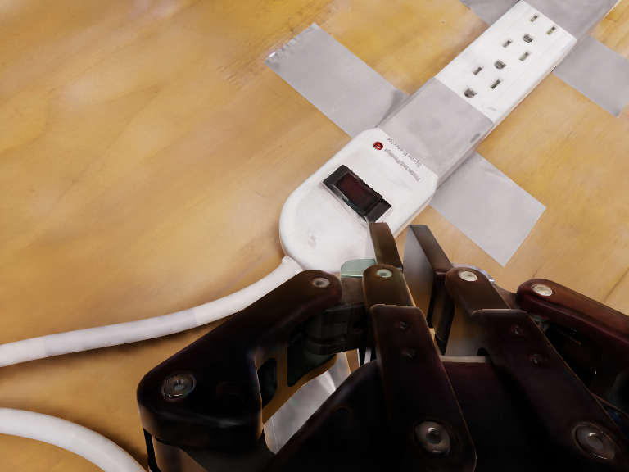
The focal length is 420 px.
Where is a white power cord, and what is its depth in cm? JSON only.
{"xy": [241, 297], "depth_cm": 20.2}
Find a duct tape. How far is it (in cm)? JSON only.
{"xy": [467, 188], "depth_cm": 24.1}
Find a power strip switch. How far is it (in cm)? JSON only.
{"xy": [368, 198], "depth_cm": 19.7}
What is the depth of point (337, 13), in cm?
28.2
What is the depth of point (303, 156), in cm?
24.4
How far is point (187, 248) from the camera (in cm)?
22.2
